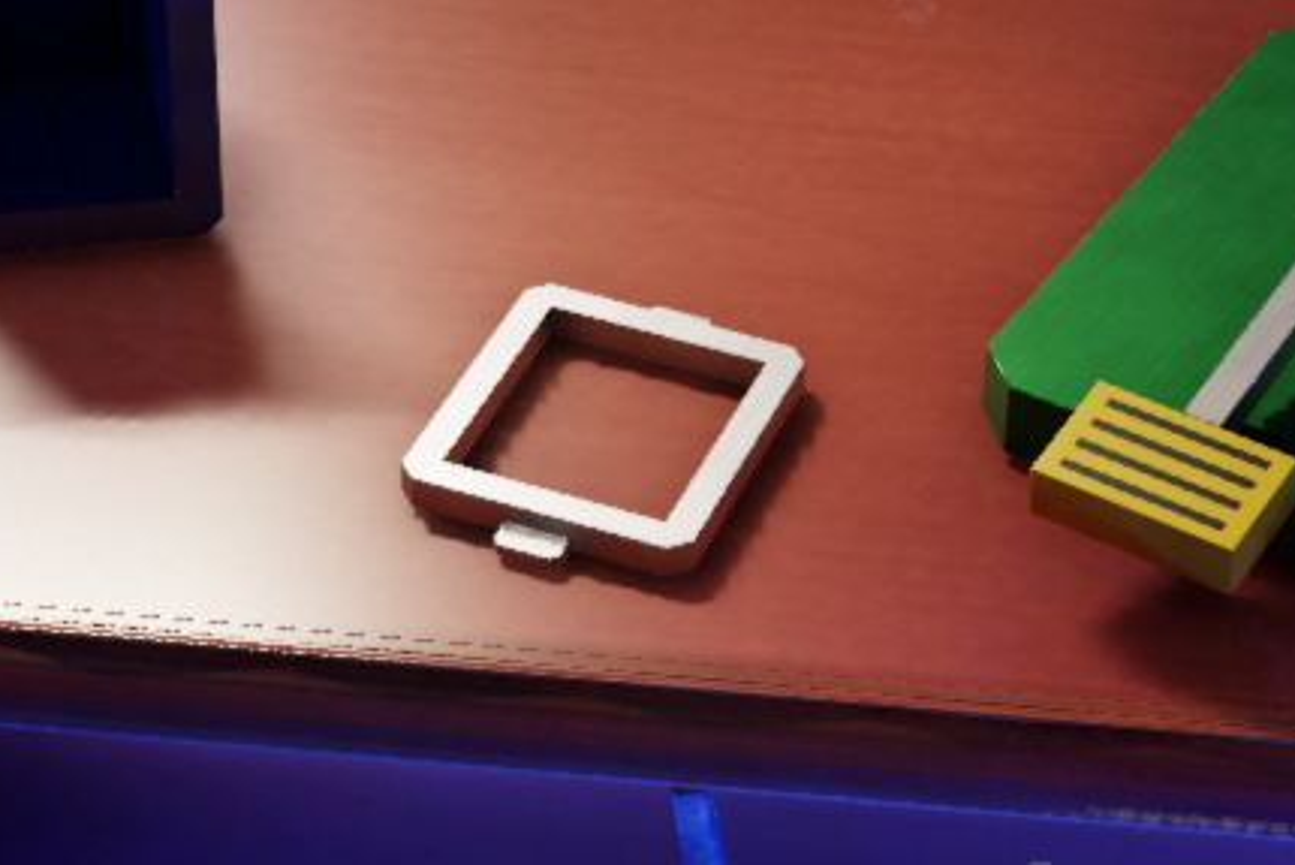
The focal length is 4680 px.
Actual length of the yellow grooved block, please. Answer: About 4.5 centimetres
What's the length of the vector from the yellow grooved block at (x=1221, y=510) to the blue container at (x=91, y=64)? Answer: About 28.2 centimetres
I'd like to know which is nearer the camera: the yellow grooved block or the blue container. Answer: The yellow grooved block
